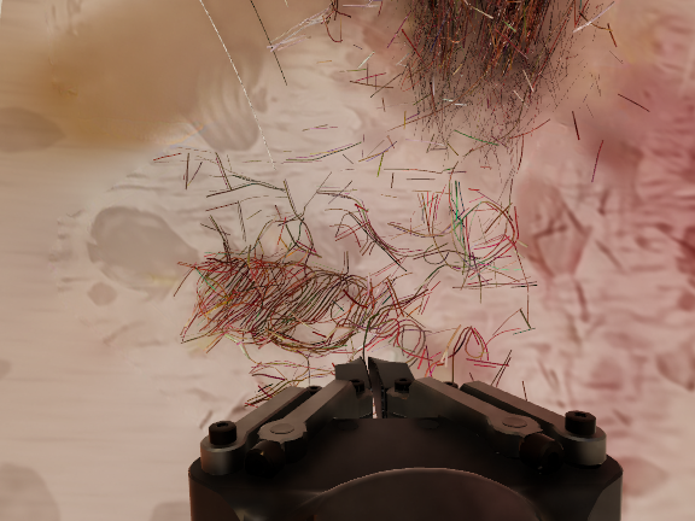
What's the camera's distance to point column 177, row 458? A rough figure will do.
31 centimetres.
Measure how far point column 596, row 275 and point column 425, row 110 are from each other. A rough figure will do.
16 centimetres.
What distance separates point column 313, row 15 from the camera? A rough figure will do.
34 centimetres.
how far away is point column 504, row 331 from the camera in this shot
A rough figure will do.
35 centimetres.
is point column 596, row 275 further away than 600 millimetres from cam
No.
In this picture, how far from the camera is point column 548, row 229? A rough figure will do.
36 centimetres.
